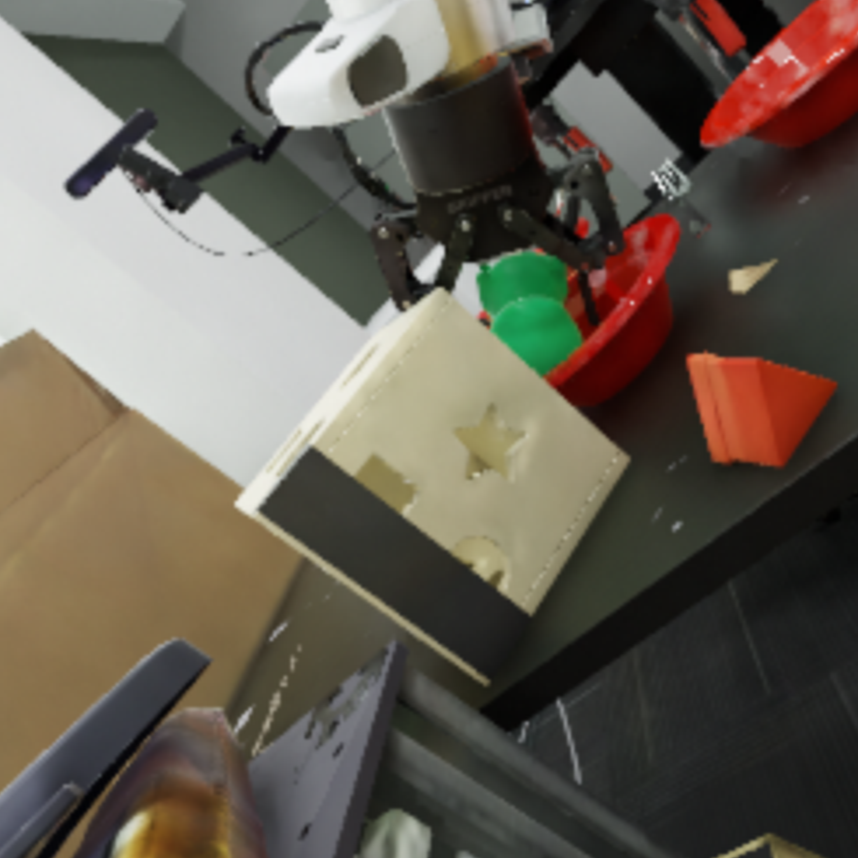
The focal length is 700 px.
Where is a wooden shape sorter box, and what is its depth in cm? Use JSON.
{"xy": [429, 502], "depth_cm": 33.6}
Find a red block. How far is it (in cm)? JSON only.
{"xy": [737, 421], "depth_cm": 29.4}
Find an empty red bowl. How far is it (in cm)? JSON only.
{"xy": [803, 61], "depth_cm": 54.6}
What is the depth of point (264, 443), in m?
1.76
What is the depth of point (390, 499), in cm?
46.0
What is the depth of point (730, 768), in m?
1.10
